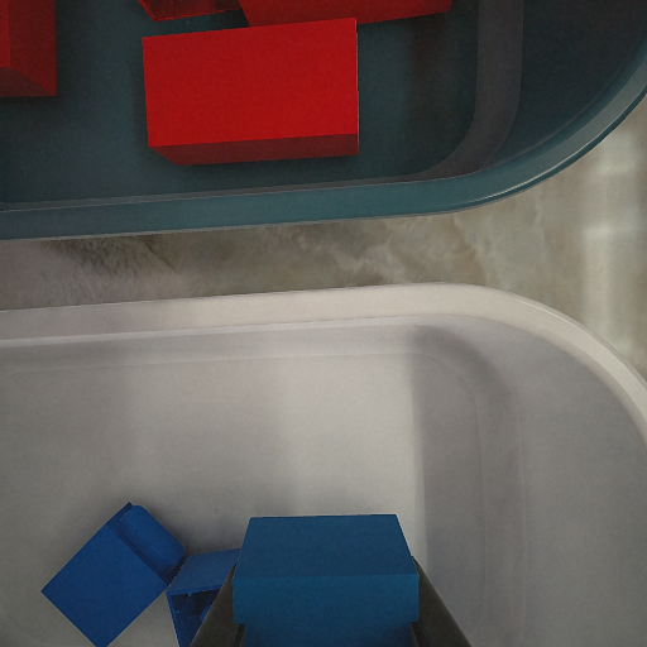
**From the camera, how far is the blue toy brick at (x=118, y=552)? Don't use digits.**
One hundred forty-five millimetres.

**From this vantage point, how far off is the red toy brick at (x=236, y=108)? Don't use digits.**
One hundred twenty-one millimetres.

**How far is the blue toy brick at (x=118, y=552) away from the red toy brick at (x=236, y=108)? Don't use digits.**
One hundred fifty-six millimetres.

